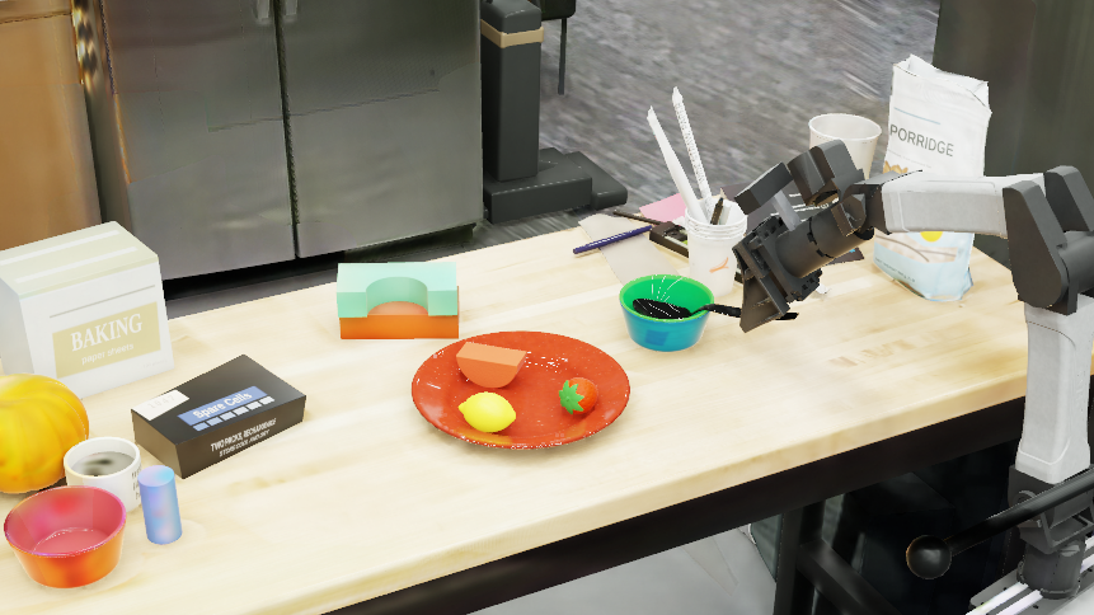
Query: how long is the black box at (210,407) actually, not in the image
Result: 0.18 m
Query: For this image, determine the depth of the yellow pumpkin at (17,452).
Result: 1.78 m
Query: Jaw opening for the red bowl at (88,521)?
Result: 0.11 m
